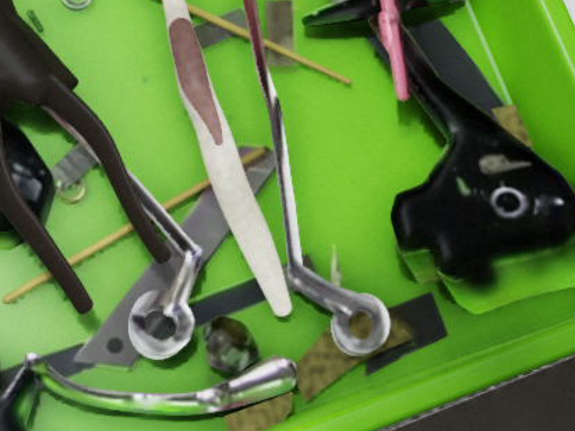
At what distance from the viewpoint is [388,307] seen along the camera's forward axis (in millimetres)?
708

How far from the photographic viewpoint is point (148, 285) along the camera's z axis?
2.281 feet

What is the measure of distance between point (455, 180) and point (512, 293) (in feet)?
0.163

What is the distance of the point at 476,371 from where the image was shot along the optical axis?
0.668 m

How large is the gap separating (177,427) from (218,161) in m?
0.097

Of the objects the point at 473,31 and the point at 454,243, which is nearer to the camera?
the point at 454,243

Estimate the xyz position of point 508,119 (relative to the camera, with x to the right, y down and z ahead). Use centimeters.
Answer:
(8.4, -3.7, 73.0)

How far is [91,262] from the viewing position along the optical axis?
2.283 ft

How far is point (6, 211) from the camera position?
0.675 meters

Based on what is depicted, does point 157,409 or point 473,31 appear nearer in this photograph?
point 157,409

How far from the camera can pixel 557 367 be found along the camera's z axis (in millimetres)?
1490

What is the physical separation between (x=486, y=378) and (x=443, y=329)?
0.045m

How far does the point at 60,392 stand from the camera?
0.673 metres

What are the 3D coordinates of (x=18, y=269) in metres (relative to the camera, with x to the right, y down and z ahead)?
(-0.096, 0.020, 0.691)

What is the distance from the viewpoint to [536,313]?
71.7 cm
